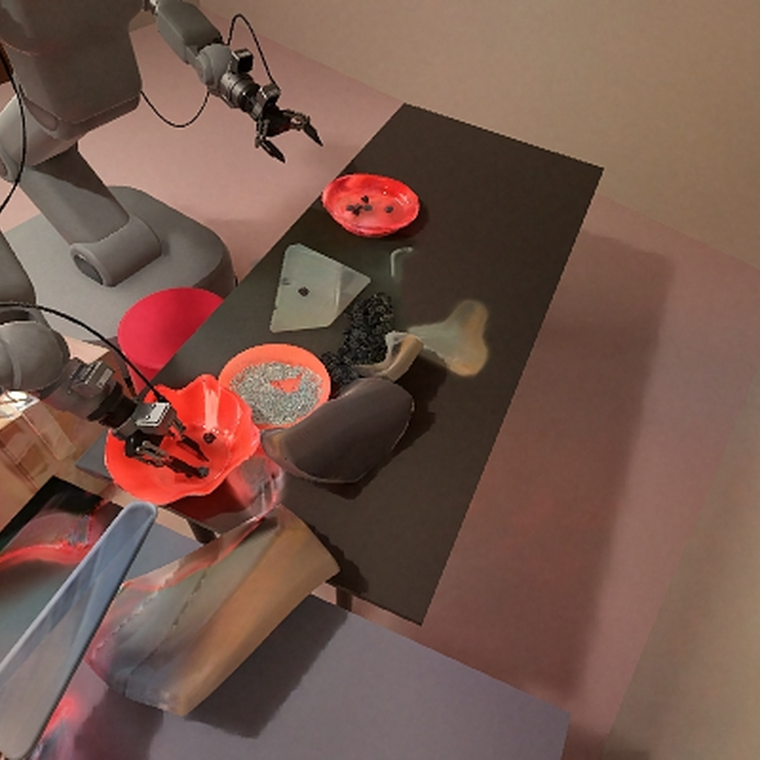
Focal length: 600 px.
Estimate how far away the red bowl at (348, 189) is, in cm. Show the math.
True span ≈ 22.1 cm
Edge pixels: (324, 206), (418, 206)
Apparent span = 418 - 324 = 94 px
Depth = focal length × true span / apparent span = 600 × 22.1 / 94 = 141.1 cm
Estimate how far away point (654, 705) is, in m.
1.223
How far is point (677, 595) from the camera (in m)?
1.507
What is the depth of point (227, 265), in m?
1.852
